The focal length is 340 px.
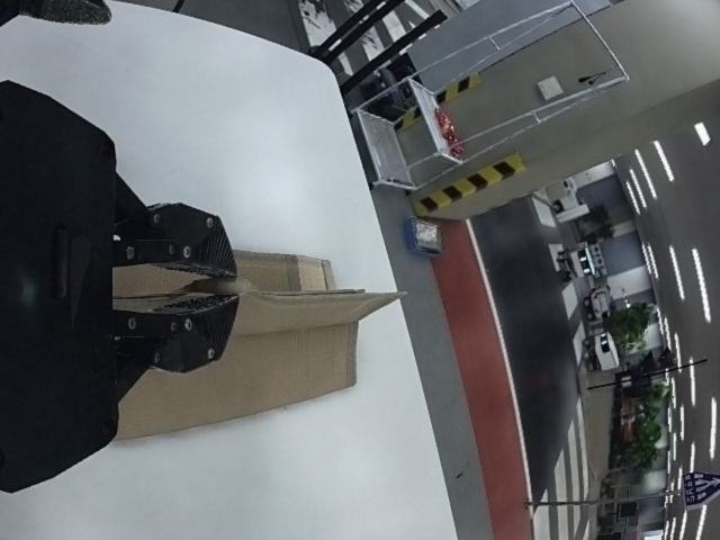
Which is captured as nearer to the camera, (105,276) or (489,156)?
(105,276)

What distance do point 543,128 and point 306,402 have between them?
1914 millimetres

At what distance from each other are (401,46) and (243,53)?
5.150ft

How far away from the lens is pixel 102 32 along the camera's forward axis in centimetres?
25.8

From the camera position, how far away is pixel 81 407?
54 mm

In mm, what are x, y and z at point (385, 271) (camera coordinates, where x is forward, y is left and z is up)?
(507, -38, -3)

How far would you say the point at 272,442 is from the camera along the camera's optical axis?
303 mm

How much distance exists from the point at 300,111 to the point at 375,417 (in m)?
0.45

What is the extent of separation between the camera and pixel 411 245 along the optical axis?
2.02 metres

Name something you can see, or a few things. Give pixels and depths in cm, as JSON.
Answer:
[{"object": "black bar", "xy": [410, 38], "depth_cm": 156.3}, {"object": "blue bin", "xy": [426, 234], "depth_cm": 206.1}, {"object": "rack", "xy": [383, 156], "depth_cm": 201.1}]

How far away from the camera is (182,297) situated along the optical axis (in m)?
0.19

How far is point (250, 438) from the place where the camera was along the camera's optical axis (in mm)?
289

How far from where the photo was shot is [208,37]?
379mm

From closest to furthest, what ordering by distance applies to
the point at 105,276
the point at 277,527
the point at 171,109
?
the point at 105,276 < the point at 277,527 < the point at 171,109

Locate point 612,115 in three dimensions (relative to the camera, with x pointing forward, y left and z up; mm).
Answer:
(1314, -1349, 826)

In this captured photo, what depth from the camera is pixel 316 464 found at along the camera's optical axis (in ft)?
1.08

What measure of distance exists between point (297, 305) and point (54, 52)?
40.7 cm

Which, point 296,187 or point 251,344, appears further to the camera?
point 296,187
